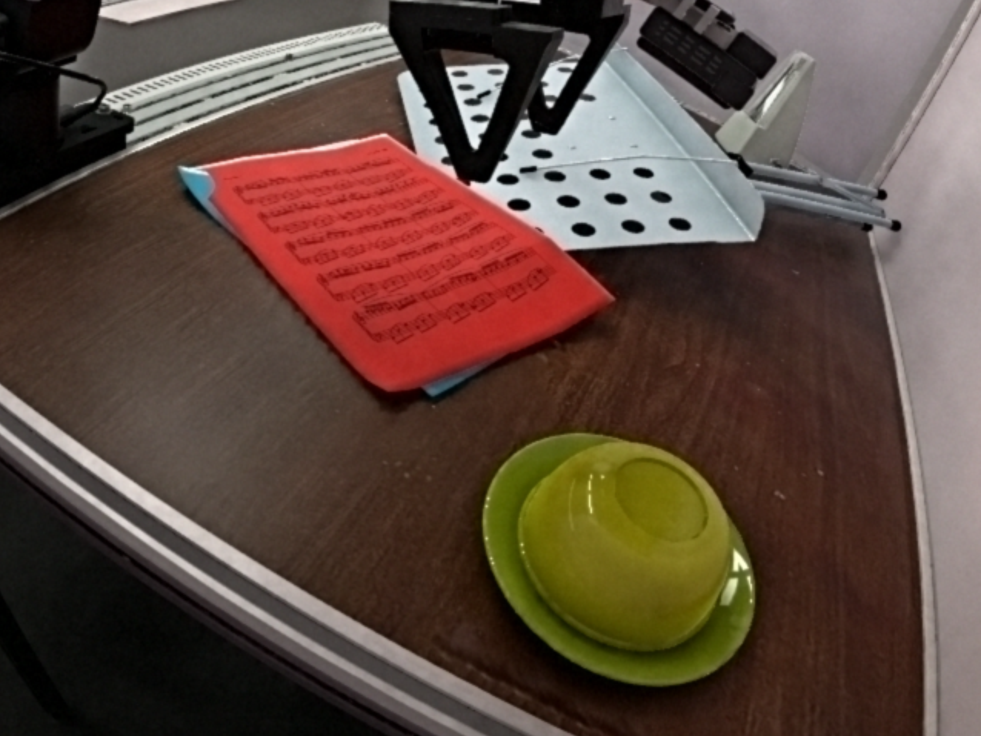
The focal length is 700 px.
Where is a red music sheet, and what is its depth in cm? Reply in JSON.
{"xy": [442, 254], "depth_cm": 50.1}
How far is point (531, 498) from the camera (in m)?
0.362
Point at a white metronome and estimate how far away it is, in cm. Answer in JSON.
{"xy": [740, 128], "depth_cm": 96.5}
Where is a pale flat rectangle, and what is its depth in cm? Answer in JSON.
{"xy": [139, 8], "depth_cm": 76.7}
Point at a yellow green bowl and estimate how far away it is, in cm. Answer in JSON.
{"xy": [663, 560], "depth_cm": 30.4}
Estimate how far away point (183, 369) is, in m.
0.364
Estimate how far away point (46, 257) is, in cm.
39.0
